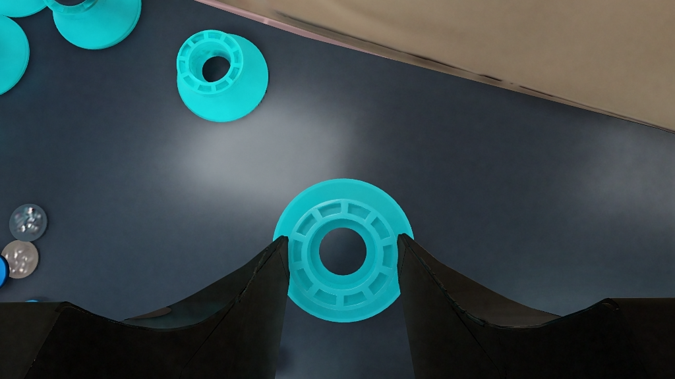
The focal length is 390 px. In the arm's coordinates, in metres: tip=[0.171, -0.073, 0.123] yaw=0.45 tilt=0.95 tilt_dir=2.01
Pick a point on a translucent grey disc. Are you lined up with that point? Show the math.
Translucent grey disc: at (33, 220)
Spot straight below the gripper: (344, 230)
Offset right in the picture ≈ -0.207 m
Offset up in the picture ≈ 0.010 m
Picture right, in the arm's axes = (cos(yaw), sin(yaw)) = (cos(0.45), sin(0.45)) = (0.900, 0.435)
Picture up, in the arm's axes = (-sin(yaw), cos(yaw)) = (-0.435, 0.900)
Move = offset right * picture right + offset up * picture up = -0.207 * (0.900, 0.435) + 0.010 * (-0.435, 0.900) = (-0.191, -0.081) m
Target = tip + move = (0.171, -0.073) + (-0.191, -0.081) = (-0.020, -0.154) m
Length of the move = sqrt((-0.191)^2 + (-0.081)^2) = 0.207 m
Lined up (within 0.02 m)? 0.207 >= 0.02, so no
